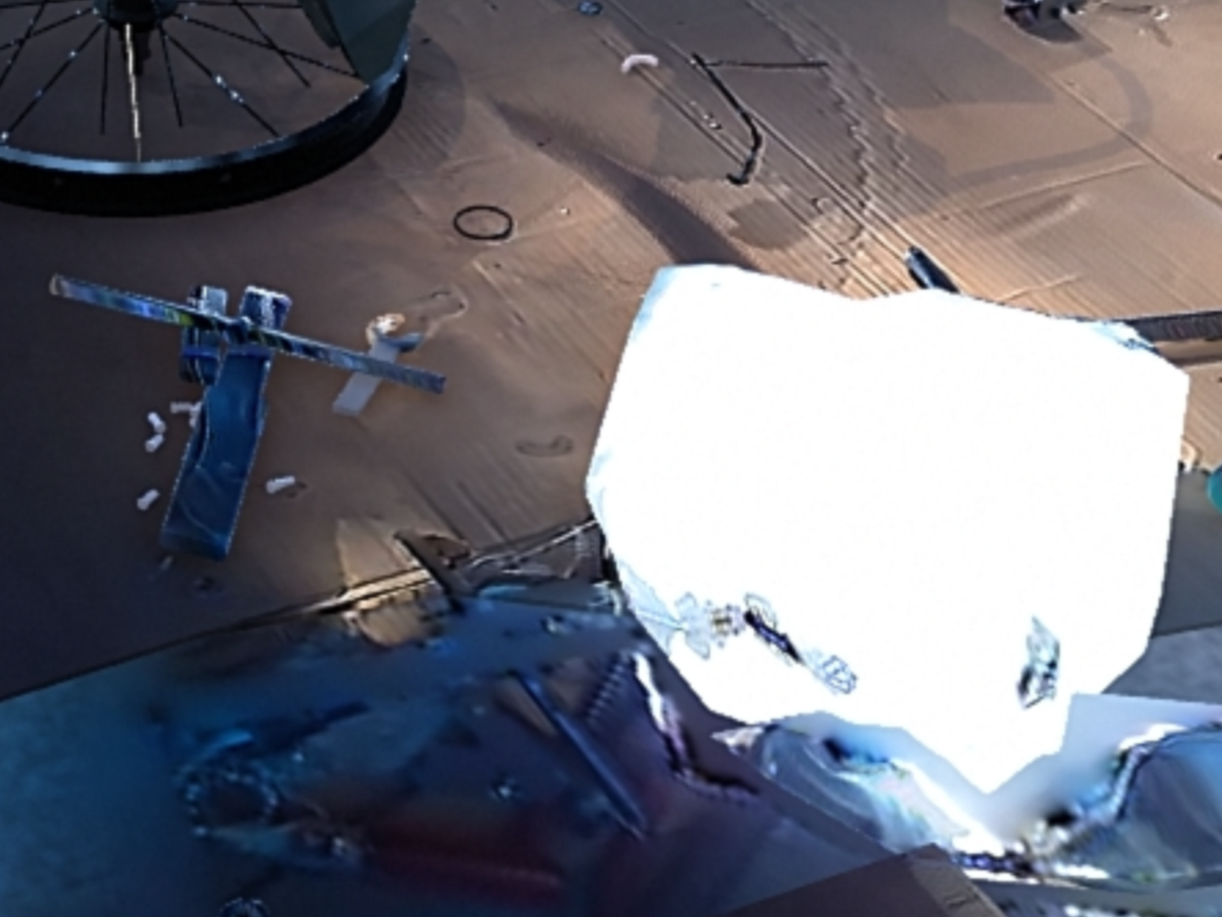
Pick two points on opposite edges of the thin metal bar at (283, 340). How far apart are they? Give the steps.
Actual span ≈ 19.2 cm
Edges: (50, 285), (445, 378)
Span in the image = √((445 − 50)² + (378 − 285)²) = 406 px
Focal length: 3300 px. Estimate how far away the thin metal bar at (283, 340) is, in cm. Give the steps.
Depth = focal length × actual span ÷ span in the image = 3300 × 19.2 ÷ 406 = 156.1 cm
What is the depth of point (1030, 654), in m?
1.312
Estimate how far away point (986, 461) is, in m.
1.367
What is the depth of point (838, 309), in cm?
147.6
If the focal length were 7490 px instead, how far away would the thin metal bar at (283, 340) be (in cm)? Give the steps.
Depth = focal length × actual span ÷ span in the image = 7490 × 19.2 ÷ 406 = 354.2 cm
